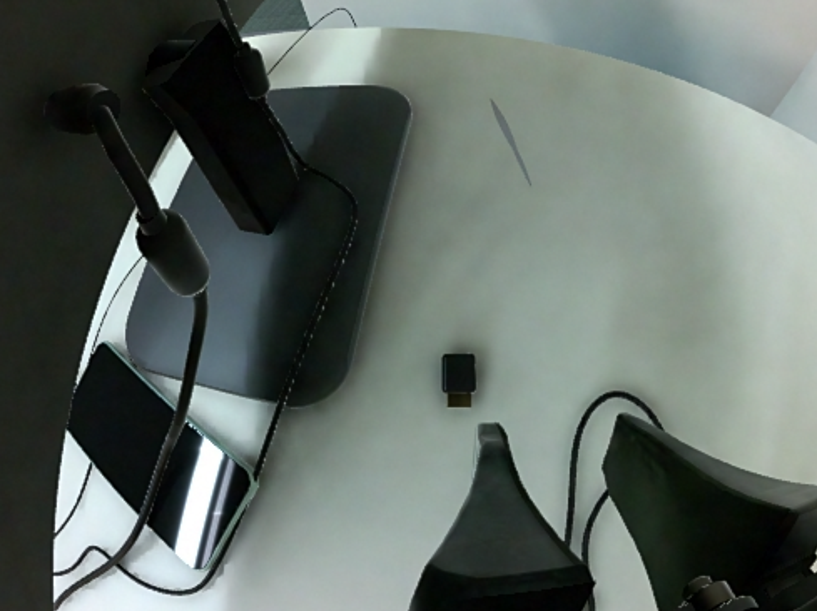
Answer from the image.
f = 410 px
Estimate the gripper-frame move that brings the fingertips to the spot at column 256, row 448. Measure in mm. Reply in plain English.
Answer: Go 125 mm to the left, 58 mm down and 76 mm forward.
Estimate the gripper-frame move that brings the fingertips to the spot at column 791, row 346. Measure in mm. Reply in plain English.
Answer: Go 208 mm to the right, 3 mm up and 76 mm forward.
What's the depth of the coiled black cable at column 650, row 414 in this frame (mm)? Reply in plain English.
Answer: 184 mm from the camera.
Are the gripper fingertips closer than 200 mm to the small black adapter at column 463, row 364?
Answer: yes
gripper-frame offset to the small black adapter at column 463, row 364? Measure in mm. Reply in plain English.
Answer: The fingertips will meet the small black adapter at column 463, row 364 after a gripper-frame move of 17 mm to the left, 10 mm down and 84 mm forward.
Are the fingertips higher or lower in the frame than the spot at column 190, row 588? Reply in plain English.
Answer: The fingertips are higher in the frame.
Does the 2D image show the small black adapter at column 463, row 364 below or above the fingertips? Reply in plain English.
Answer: The small black adapter at column 463, row 364 appears above the fingertips in the 2D image.
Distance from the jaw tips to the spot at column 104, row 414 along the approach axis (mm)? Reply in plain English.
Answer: Something like 85 mm.
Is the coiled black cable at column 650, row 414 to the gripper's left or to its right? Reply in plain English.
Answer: Right.
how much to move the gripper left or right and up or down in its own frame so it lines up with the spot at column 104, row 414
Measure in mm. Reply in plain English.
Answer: In the end effector's frame, pointing the fingers straight at the spot at column 104, row 414 calls for a shift of 239 mm to the left and 50 mm down.
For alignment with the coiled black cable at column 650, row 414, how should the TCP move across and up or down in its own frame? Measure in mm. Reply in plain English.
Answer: The alignment correction needed for the coiled black cable at column 650, row 414 in gripper coordinates is 83 mm to the right and 31 mm down.
